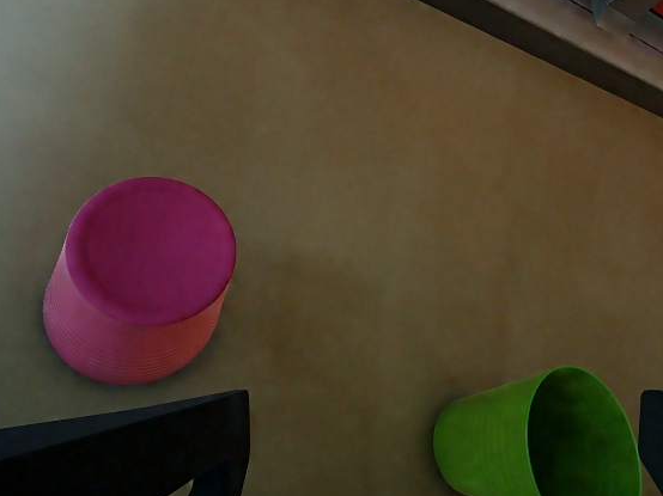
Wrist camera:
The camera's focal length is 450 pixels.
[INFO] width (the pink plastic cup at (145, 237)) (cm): 6
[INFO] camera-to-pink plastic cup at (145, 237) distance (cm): 15
